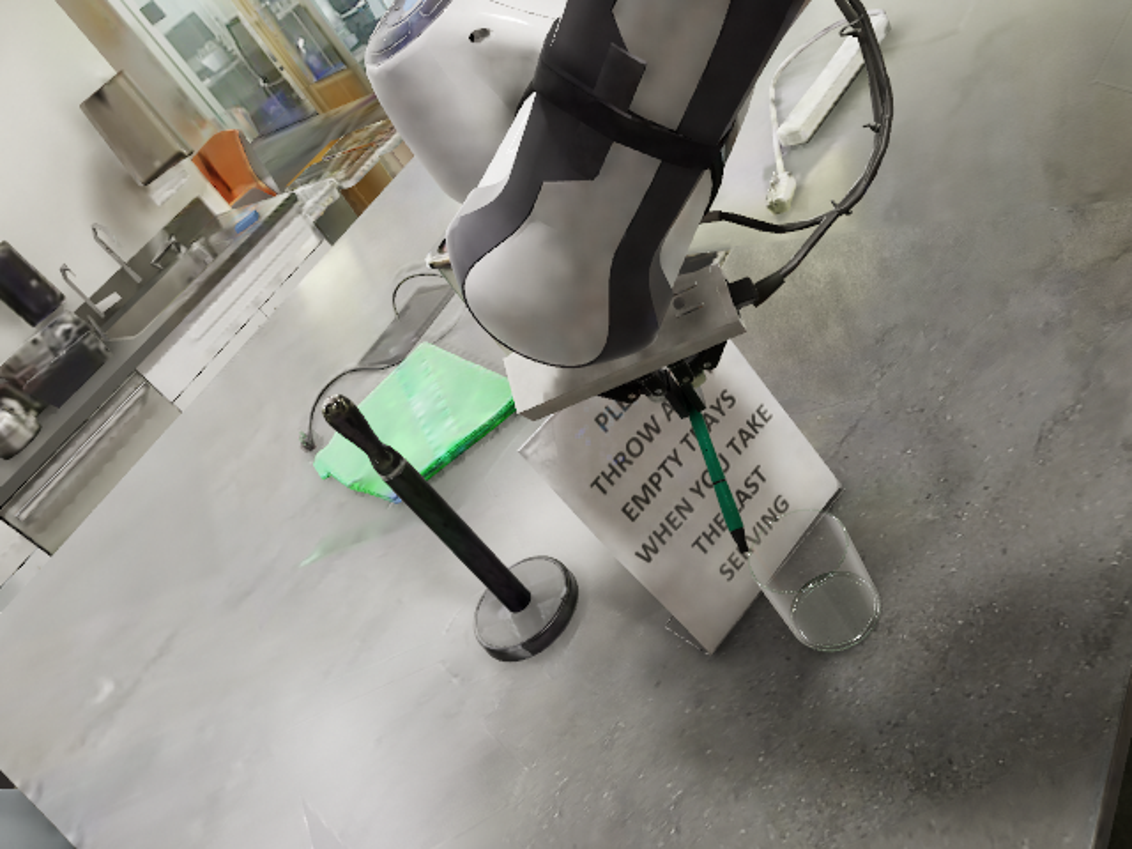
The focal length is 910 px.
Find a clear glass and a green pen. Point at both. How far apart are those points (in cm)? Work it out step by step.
Clear glass: at (842, 589), depth ≈ 69.4 cm
Green pen: at (710, 460), depth ≈ 66.9 cm
Difference across the image ≈ 14.4 cm
Depth difference = 69.4 - 66.9 = 2.5 cm
Total distance = √(difference across the image² + depth difference²) = √(14.4² + 2.5²) = 14.6 cm
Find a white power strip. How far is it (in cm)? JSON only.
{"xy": [839, 82], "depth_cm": 136.6}
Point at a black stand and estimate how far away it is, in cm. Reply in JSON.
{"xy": [533, 607], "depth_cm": 93.1}
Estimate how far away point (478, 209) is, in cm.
35.6
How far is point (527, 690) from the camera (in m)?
0.884
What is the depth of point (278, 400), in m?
1.714
